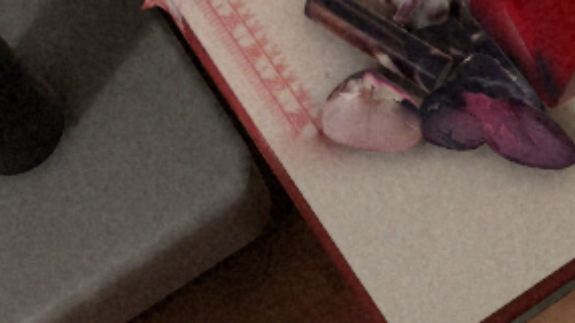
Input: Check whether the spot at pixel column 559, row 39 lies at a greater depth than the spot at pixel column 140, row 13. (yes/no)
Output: No
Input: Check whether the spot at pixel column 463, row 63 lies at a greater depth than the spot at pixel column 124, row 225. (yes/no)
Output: No
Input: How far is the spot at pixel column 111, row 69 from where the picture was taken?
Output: 1.10 m
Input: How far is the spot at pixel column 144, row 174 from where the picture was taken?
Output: 1.06 m
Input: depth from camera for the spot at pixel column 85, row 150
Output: 1.07 m
